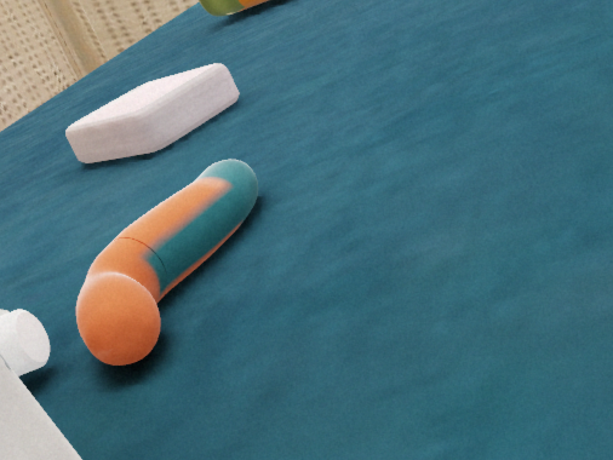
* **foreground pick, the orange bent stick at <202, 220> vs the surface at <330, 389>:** The surface at <330, 389>.
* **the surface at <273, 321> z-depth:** 19.9 centimeters.
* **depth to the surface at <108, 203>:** 36.9 centimeters.
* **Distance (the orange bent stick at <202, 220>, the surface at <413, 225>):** 6.1 centimeters.
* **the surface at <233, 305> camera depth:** 21.7 centimeters.
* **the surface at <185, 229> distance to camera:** 24.6 centimeters.
